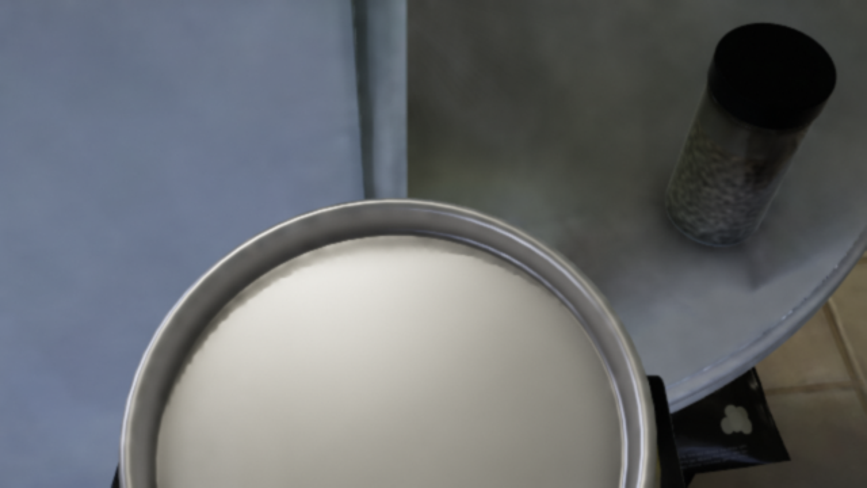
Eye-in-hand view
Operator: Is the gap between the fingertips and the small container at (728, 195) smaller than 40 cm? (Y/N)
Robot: Y
